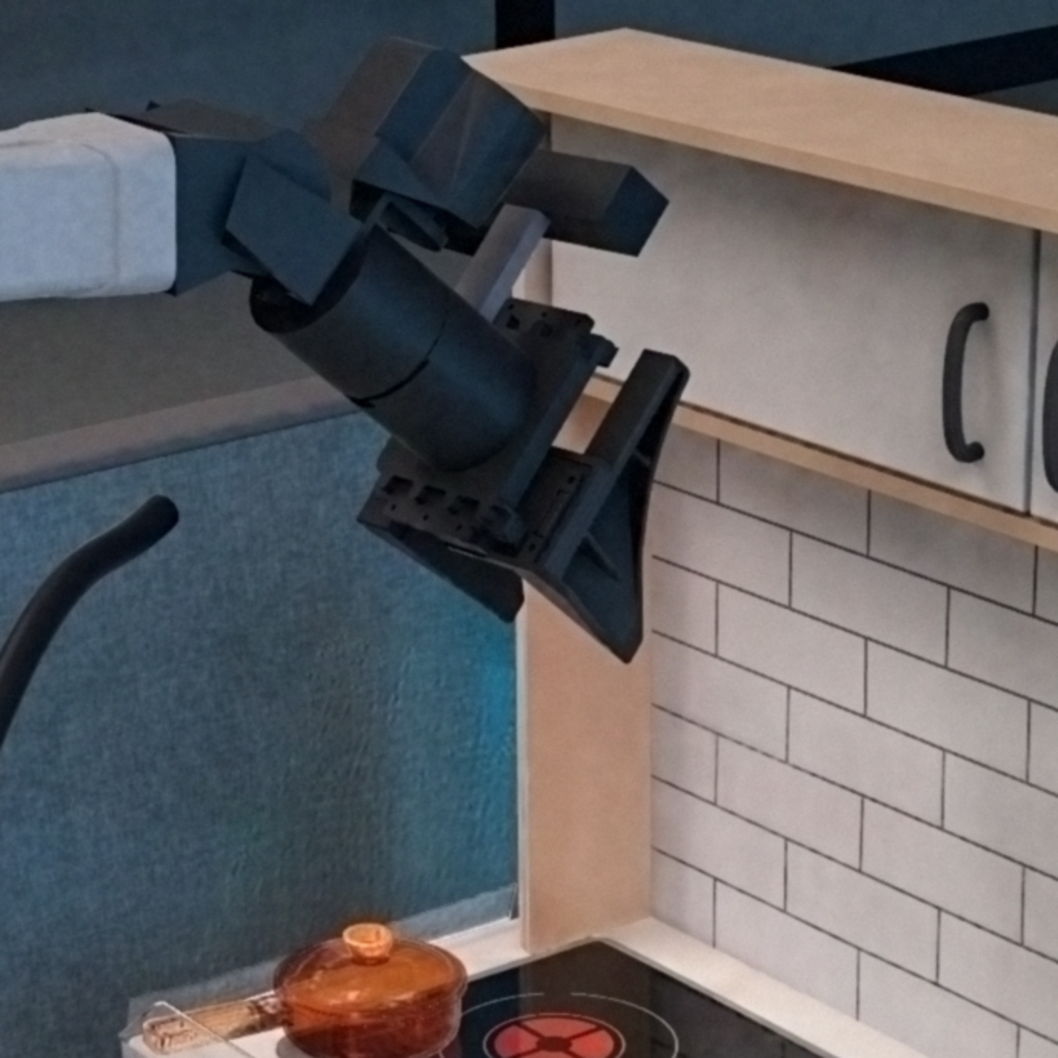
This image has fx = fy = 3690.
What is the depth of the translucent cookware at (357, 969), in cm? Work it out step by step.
Real span ≈ 8.2 cm
Opposite edges: (280, 969), (461, 969)
Span in pixels = 461 - 280 = 181 px
Depth = focal length * real span / span in pixels = 3690 * 8.2 / 181 = 167.2 cm
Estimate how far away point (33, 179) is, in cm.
126.9
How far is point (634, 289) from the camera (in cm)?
160.8
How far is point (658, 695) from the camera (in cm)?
175.9
